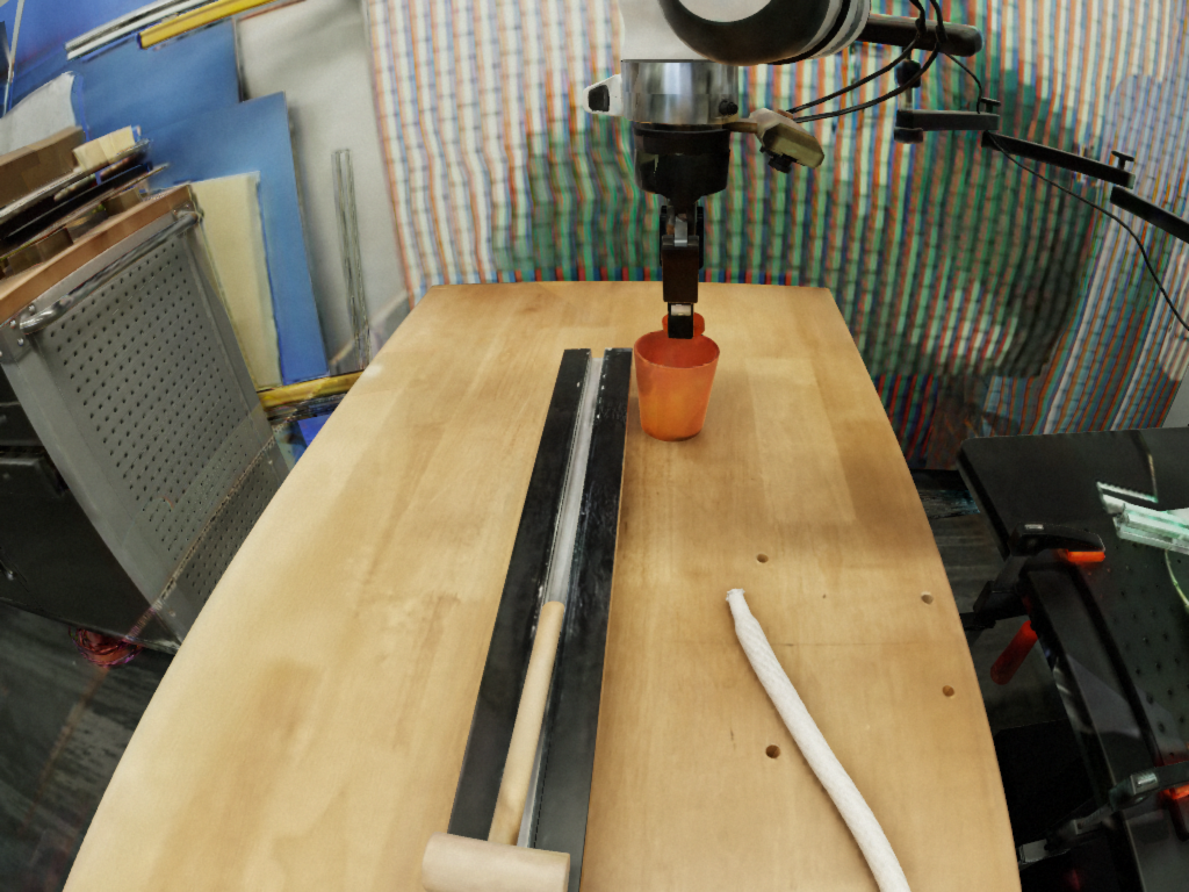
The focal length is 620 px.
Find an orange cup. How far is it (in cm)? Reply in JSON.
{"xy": [691, 375], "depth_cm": 52.2}
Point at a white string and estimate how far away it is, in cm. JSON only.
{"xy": [773, 683], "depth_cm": 35.6}
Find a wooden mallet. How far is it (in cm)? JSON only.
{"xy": [487, 869], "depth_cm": 21.6}
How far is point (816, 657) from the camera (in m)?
0.38
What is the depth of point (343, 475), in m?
0.56
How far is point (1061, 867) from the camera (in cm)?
33.3
